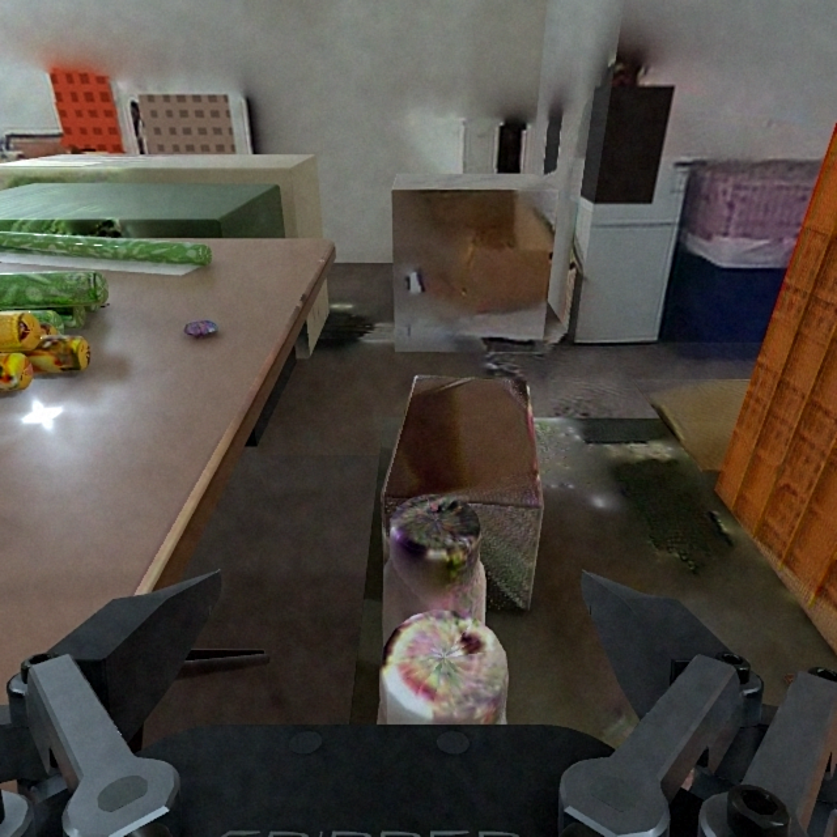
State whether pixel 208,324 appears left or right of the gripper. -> left
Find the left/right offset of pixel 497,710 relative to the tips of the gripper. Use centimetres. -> right 4.1cm
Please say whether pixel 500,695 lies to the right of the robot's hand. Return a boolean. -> true
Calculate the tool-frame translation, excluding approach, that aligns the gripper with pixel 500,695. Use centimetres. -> right 4.1cm, down 8.7cm
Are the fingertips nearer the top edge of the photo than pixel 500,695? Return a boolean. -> true
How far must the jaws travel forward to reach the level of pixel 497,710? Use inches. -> 2.6in
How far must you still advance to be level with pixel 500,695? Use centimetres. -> 6.5cm
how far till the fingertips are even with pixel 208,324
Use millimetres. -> 333mm
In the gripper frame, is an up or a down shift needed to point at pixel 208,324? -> up
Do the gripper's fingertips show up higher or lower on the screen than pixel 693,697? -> higher
